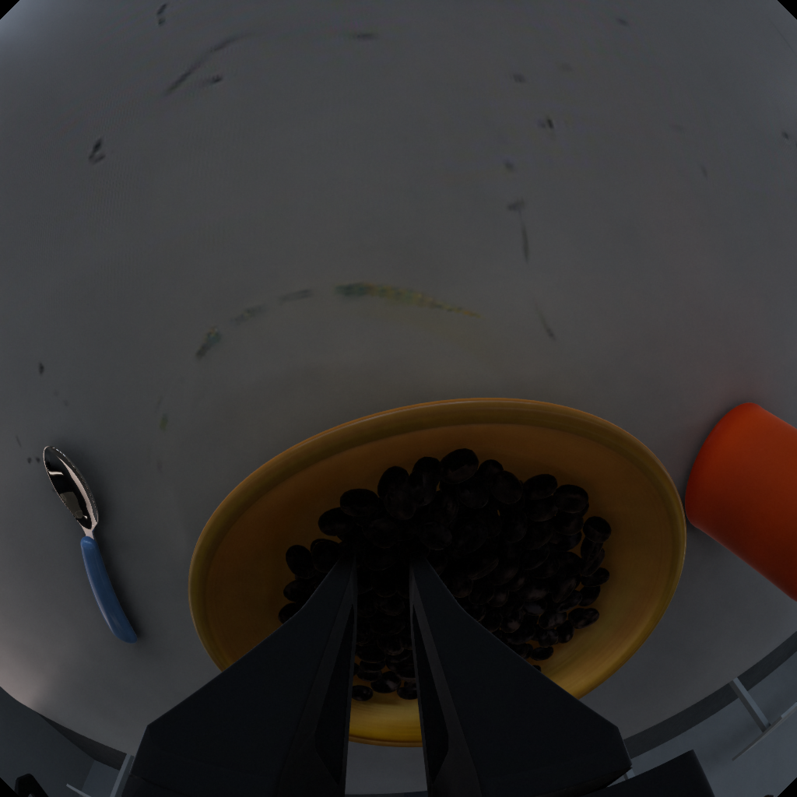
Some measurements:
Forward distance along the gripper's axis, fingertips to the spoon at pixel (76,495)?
2.8 cm
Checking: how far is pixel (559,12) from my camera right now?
8.0 cm
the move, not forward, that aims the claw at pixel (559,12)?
right by 6.7 cm, up by 19.0 cm
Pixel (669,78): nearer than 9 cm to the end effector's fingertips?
no
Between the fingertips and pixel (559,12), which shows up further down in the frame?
the fingertips
